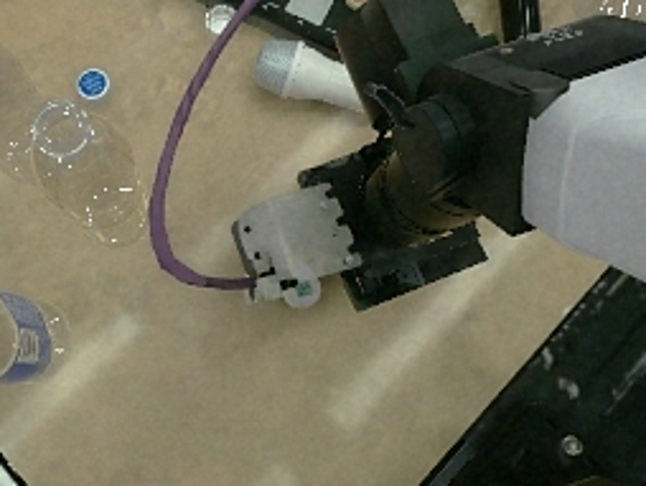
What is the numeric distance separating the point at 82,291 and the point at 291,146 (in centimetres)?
22.2

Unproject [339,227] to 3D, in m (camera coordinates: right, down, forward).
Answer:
(0.007, -0.011, 0.386)

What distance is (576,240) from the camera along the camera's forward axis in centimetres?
20.5

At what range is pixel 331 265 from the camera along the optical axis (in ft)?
1.225

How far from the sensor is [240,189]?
0.484 metres

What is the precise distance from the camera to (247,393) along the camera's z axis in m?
0.454

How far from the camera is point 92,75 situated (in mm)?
461

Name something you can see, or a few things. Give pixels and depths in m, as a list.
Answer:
- white microphone (283,69): 0.466 m

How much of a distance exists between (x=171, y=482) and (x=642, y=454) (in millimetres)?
361

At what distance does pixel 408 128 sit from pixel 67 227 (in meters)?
0.330

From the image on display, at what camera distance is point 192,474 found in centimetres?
43.3

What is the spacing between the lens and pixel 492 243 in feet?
1.710

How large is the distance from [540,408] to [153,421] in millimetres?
293

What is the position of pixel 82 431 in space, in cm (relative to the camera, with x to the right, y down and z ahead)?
(-19.1, 15.0, 42.0)

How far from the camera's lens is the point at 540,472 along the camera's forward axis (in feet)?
1.514
